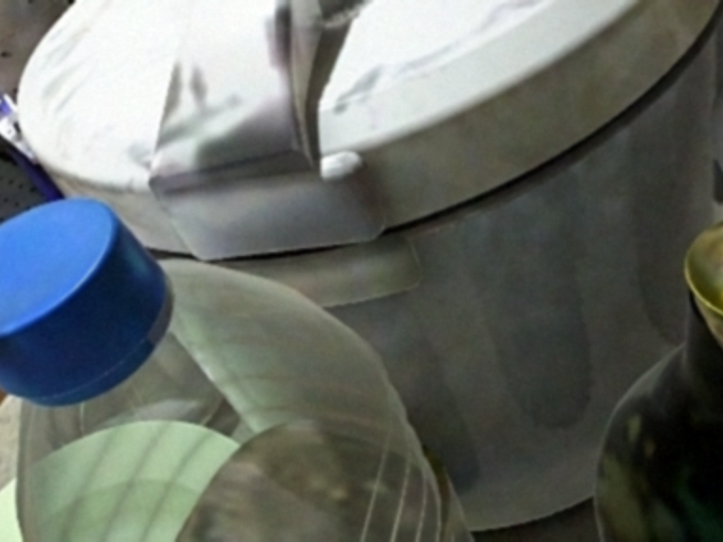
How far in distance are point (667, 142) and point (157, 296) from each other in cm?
16.5

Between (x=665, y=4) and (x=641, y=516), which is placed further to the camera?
(x=665, y=4)

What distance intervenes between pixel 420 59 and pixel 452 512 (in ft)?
0.466

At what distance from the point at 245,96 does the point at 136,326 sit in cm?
7.7

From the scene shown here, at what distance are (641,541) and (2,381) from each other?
145 millimetres

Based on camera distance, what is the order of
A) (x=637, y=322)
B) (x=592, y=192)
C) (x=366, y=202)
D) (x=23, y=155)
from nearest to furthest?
(x=366, y=202)
(x=592, y=192)
(x=637, y=322)
(x=23, y=155)

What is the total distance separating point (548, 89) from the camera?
19.7 centimetres

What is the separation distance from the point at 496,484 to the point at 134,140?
201mm

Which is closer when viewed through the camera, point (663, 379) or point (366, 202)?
point (663, 379)

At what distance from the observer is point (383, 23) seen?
220 millimetres

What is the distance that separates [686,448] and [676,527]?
0.020 m

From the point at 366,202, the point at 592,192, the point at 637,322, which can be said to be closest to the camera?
the point at 366,202

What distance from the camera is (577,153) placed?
0.214m

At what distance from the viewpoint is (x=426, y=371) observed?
261 mm

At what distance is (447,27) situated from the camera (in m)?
0.208

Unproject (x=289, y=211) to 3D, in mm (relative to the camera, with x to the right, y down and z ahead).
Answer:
(-19, -16, 202)

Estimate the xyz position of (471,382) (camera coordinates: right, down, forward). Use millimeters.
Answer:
(38, 39, 268)

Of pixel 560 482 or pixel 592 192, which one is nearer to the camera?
pixel 592 192

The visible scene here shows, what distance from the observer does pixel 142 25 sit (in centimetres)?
28.0

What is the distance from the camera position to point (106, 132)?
23.3 centimetres

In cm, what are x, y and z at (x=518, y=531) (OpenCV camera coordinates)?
(7.4, 12.3, 36.5)

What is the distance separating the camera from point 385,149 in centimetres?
19.5

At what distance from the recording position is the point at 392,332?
9.66 inches
